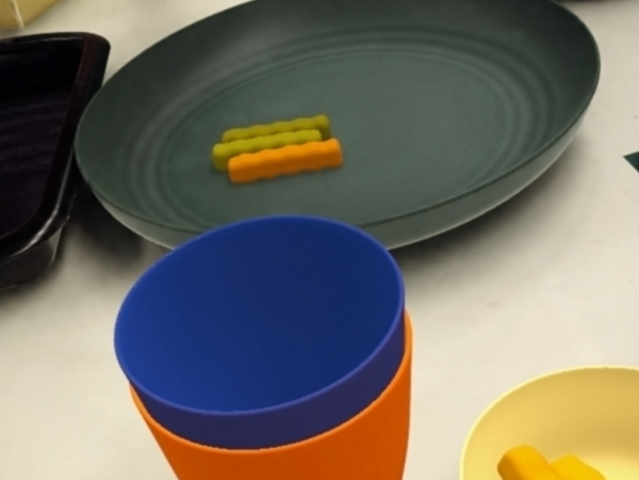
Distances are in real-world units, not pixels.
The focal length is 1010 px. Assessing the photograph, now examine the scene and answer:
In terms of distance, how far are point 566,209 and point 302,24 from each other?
220mm

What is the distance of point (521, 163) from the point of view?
15.72 inches

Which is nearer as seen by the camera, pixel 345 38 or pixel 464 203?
pixel 464 203

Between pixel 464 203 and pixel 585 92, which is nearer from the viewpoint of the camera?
pixel 464 203

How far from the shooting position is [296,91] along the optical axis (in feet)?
1.790

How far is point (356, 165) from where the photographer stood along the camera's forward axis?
474 millimetres

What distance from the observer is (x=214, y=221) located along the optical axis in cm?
45.6

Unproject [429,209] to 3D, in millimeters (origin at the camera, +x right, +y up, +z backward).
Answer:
(42, 12, -387)

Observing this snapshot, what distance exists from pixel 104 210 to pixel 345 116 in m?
0.131

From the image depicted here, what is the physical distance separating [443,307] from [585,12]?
0.860ft

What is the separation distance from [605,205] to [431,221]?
0.087 meters

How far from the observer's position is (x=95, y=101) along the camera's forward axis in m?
0.513

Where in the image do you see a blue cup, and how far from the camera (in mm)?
[205,363], 306 mm

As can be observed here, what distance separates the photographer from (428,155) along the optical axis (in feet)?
1.546

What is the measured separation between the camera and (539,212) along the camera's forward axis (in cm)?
43.6

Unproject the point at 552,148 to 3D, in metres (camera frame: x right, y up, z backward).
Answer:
(0.093, 0.036, -0.411)

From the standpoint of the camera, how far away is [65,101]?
1.958 feet
